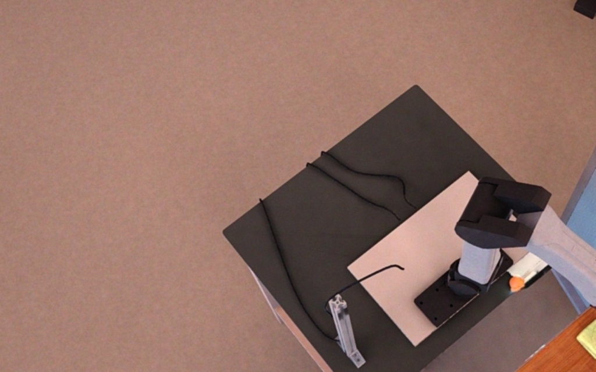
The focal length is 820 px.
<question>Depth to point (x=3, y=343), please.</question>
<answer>2.41 meters</answer>
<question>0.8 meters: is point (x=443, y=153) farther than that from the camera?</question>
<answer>Yes</answer>
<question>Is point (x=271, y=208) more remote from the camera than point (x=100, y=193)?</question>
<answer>No</answer>
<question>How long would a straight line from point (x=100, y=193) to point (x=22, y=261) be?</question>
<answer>0.31 meters</answer>
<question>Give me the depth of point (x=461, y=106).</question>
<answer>2.55 meters</answer>
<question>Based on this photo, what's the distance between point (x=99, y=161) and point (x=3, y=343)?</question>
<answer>0.62 meters</answer>
